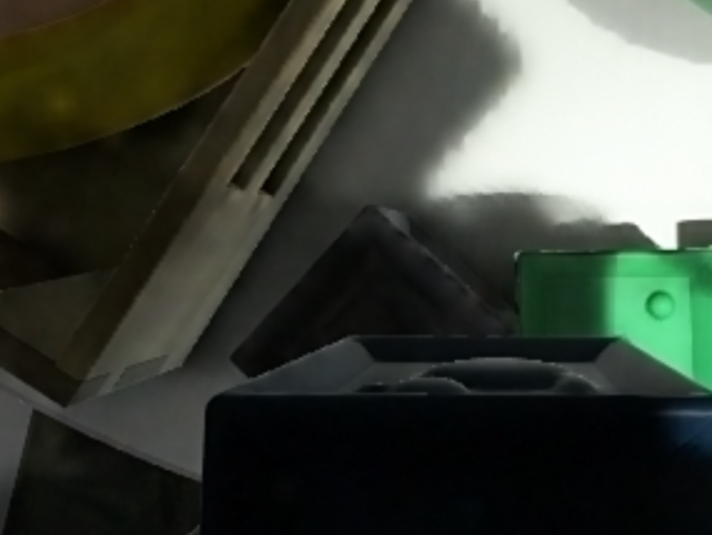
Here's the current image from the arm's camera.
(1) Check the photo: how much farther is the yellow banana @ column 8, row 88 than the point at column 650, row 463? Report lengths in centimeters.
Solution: 13.5 cm
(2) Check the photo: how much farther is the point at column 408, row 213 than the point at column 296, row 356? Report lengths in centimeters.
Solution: 4.2 cm
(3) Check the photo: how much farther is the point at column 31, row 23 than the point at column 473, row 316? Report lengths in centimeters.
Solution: 8.6 cm
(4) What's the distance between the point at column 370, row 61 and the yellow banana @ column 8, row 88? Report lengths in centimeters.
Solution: 10.4 cm
